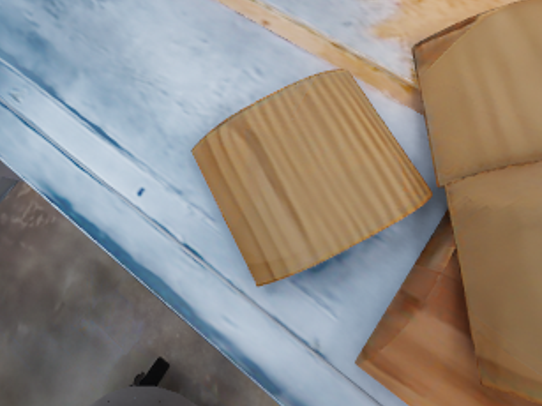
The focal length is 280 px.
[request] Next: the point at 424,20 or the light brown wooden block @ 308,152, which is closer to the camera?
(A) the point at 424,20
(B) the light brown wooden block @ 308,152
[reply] B
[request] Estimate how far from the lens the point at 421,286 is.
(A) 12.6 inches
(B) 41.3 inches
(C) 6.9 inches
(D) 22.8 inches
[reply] C
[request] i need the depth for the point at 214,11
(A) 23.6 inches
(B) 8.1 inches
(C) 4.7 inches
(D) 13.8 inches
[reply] B
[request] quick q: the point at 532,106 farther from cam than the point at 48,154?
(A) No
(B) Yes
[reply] A
